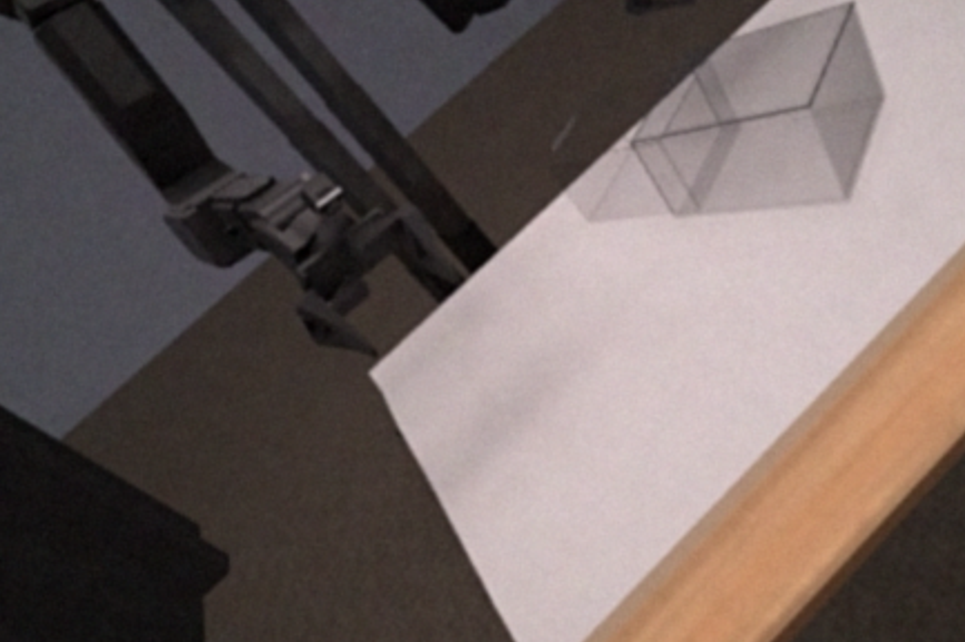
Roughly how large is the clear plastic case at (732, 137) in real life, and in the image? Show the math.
True size: about 24.2 cm
Edge pixels: (644, 165), (884, 91)
Size in pixels = sqrt((884 - 644)^2 + (165 - 91)^2) = 251 px
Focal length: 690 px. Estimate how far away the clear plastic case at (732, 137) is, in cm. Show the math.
Depth = focal length * true size / size in pixels = 690 * 24.2 / 251 = 66.5 cm
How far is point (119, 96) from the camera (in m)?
0.839
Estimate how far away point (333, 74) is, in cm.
114.4
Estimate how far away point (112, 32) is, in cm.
83.7
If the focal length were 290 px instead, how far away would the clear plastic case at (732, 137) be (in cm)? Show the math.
Depth = focal length * true size / size in pixels = 290 * 24.2 / 251 = 28.0 cm
